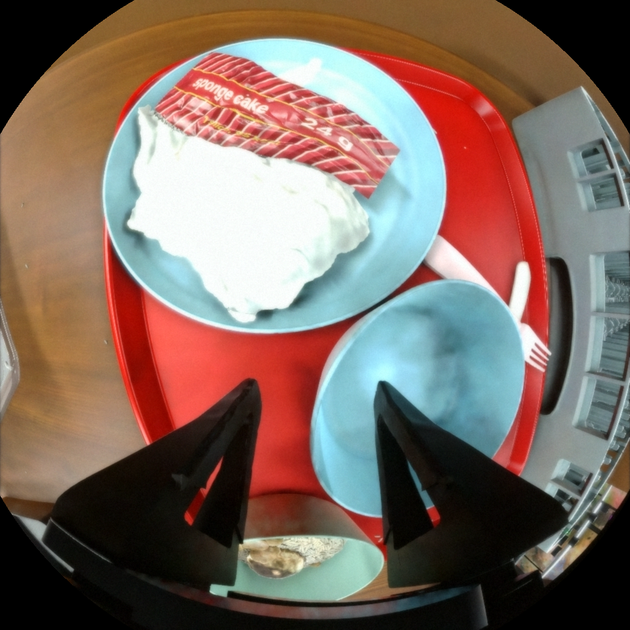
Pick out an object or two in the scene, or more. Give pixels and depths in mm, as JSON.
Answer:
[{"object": "white spoon", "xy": [518, 298], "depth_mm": 146}, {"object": "red wrapper", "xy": [257, 106], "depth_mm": 85}, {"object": "white paper napkin", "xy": [260, 210], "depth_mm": 96}, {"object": "white rice", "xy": [275, 550], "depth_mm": 121}]

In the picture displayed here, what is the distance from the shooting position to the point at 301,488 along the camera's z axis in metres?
0.135

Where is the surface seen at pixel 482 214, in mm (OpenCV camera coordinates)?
(122, -73, 144)

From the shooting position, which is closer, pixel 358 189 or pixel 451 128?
pixel 358 189

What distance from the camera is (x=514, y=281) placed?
0.148 m

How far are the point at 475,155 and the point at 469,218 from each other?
6.2 centimetres

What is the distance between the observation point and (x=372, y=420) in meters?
0.136

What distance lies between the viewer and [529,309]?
0.515 ft

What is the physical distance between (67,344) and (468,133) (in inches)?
13.22

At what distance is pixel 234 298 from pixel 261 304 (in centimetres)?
1.4

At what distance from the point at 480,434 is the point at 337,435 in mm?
89

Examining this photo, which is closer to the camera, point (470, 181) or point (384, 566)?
point (470, 181)

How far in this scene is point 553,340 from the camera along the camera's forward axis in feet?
0.554

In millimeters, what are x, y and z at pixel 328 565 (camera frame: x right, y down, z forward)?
(11, 200, 128)

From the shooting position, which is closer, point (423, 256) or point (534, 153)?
point (423, 256)

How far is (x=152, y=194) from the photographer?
0.085 metres

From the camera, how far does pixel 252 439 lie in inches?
3.22

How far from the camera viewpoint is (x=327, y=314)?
4.39 inches
